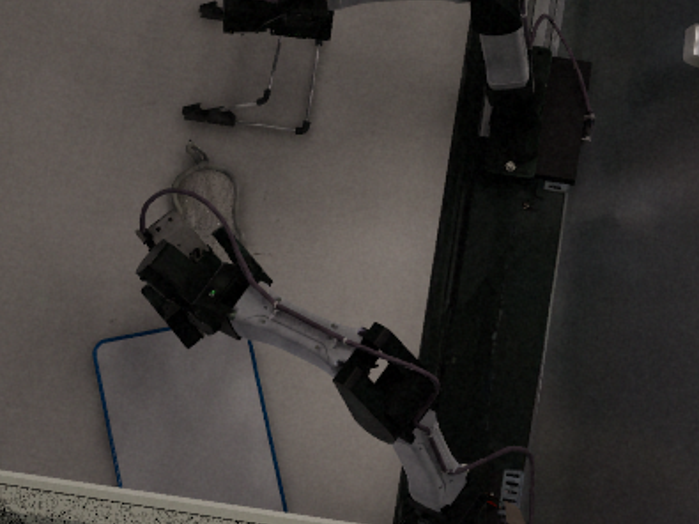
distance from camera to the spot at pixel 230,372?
4.30m.
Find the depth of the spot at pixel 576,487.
4.26m.
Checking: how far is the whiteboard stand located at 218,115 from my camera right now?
4.40m.
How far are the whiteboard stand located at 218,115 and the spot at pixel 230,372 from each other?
0.36m.
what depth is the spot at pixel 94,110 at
4.43m.
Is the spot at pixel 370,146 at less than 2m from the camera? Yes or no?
No.
